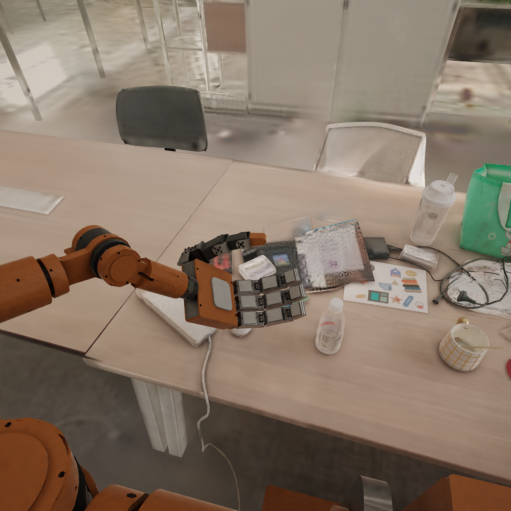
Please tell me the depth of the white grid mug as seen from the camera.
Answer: 84.3cm
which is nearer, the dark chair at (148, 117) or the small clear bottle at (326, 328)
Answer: the small clear bottle
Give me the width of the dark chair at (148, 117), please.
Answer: 31.3cm
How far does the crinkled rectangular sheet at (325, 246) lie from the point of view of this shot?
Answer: 114.2cm
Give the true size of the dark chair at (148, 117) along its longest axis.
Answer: 47.0cm
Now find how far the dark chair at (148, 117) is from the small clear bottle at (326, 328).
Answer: 160.6cm
